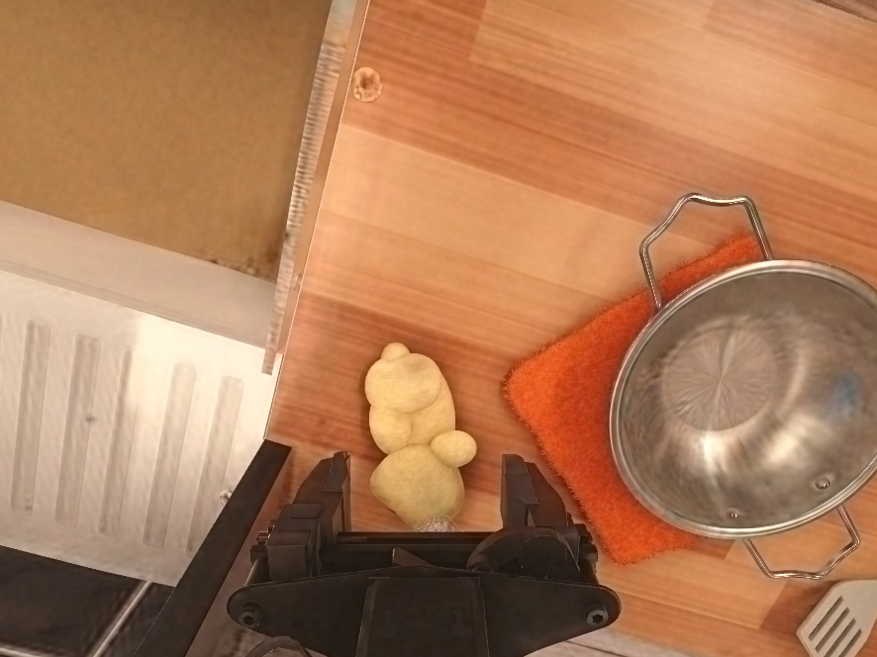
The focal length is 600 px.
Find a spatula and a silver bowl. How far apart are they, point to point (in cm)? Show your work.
Spatula: pixel (875, 595), depth ≈ 25.3 cm
Silver bowl: pixel (768, 374), depth ≈ 21.8 cm
Gap across the image ≈ 11.4 cm
Depth gap = 25.3 - 21.8 = 3.5 cm
Distance = √(gap across the image² + depth gap²) = √(11.4² + 3.5²) = 11.9 cm
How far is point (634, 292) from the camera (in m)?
0.21
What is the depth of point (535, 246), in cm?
21.0
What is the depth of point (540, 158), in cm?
20.0
